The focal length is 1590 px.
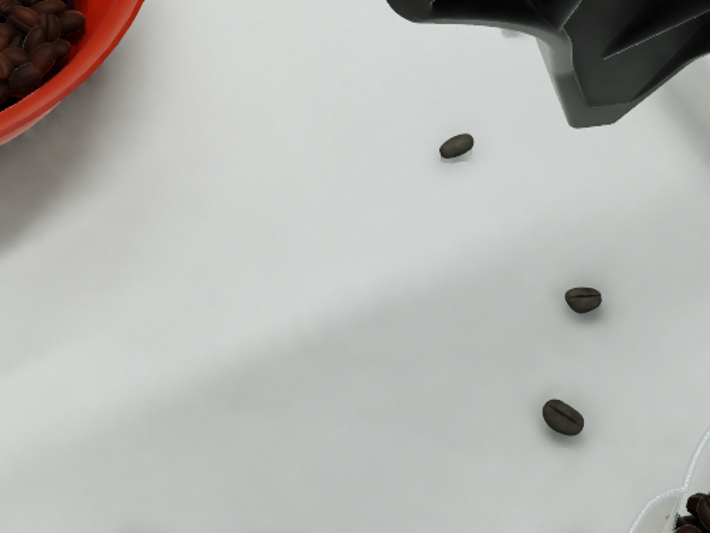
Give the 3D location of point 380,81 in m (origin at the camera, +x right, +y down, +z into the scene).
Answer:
(0.008, -0.058, 0.502)

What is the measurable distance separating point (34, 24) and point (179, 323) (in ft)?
0.331

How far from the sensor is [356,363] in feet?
1.509

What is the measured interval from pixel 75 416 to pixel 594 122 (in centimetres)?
19.4

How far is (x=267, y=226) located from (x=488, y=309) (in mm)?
71

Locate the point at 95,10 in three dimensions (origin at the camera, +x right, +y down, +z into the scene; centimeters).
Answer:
(-7.9, -7.8, 49.0)

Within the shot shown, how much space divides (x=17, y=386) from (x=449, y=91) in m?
0.160

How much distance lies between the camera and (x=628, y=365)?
1.514 ft

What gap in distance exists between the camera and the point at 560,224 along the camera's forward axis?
1.578 feet

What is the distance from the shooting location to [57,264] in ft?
1.548

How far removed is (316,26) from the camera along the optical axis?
1.674 ft

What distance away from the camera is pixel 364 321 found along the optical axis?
0.466 metres

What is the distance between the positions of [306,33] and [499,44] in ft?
0.203

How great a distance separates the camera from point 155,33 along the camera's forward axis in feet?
1.665

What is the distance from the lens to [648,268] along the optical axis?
18.70 inches

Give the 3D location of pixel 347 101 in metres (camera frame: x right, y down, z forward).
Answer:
(-0.002, -0.052, 0.498)

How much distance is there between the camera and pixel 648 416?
455 mm
